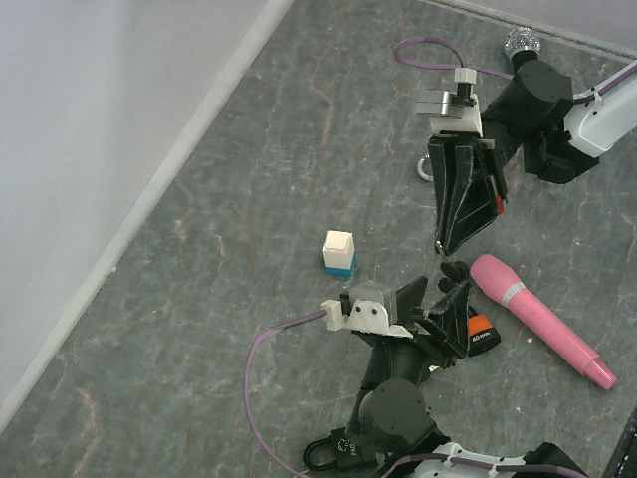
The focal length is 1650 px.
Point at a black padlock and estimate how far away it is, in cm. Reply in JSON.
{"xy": [348, 463], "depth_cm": 198.3}
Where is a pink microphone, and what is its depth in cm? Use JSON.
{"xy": [497, 282], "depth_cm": 207.9}
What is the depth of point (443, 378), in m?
2.058
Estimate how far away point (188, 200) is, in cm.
226.0
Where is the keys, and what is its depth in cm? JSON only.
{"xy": [459, 267], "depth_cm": 181.7}
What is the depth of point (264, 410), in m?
2.062
